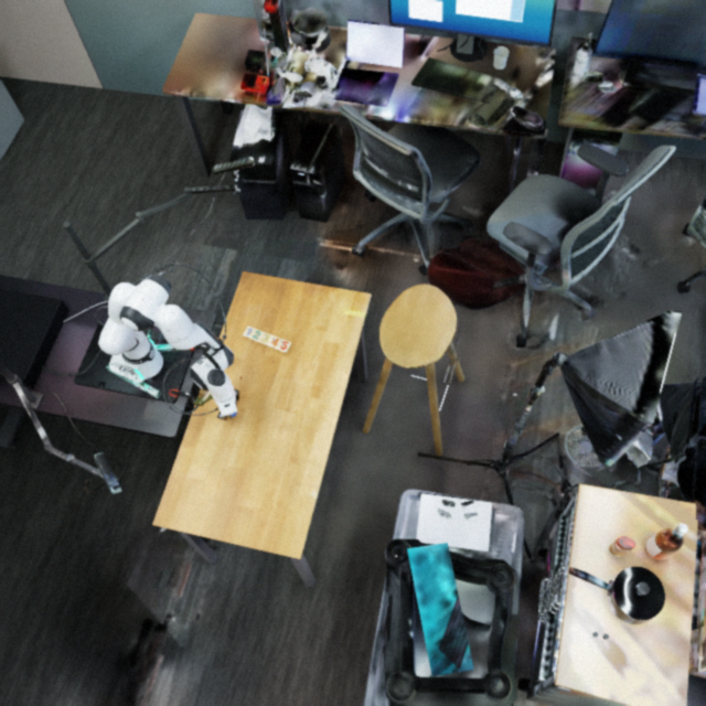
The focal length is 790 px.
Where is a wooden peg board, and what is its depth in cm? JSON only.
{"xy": [281, 346], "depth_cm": 335.9}
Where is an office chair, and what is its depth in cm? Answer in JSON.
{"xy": [527, 230], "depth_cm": 359.5}
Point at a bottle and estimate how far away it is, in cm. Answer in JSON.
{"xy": [673, 542], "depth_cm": 255.9}
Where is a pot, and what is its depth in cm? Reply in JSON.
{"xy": [595, 580], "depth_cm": 259.5}
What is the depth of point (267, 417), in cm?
322.3
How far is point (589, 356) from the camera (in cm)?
248.6
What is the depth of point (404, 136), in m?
4.206
